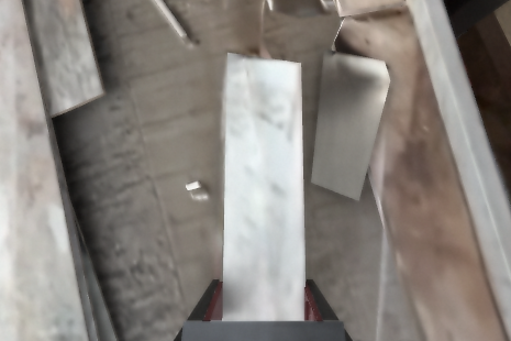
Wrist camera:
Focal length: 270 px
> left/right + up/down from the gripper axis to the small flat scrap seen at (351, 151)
Right by 6.6 centimetres, then up by 9.8 centimetres
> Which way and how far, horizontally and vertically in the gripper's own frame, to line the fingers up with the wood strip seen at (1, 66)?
Left by 19.3 centimetres, then up by 16.0 centimetres
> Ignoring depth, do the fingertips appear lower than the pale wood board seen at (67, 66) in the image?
Yes
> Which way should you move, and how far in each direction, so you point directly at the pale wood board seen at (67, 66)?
Left by 14.7 centimetres, then up by 16.2 centimetres
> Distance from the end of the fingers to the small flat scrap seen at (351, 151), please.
About 11.9 centimetres
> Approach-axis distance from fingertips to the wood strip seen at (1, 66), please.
About 1.1 centimetres
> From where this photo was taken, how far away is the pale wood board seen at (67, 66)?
About 20.3 centimetres
